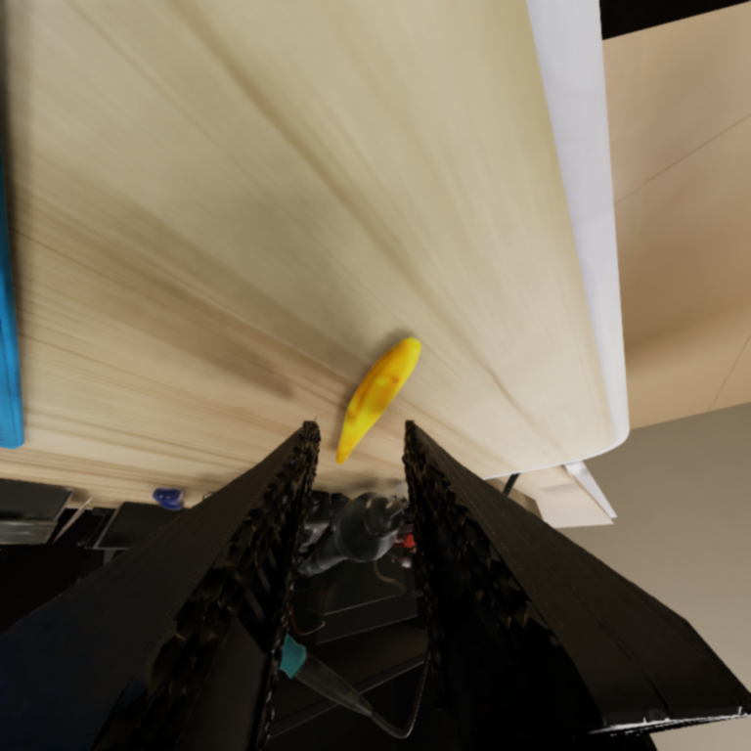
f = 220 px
How much higher or lower than the tool line is the surface at (35, 490), as seen by the wrist camera? -> down 12.5 centimetres
Give the vertical distance between the gripper's pointing direction and the surface at (369, 548) in the hand-mounted camera view. -> down 14.8 centimetres
What move do the gripper fingers need, in their own frame, to reach the surface at (361, 534)? -> left 0.5 centimetres, down 14.0 centimetres, forward 2.3 centimetres
I'd like the distance from the camera to the surface at (369, 548). -> around 18.7 centimetres
Sideways distance, fingertips to the surface at (35, 490)? -> left 30.7 centimetres
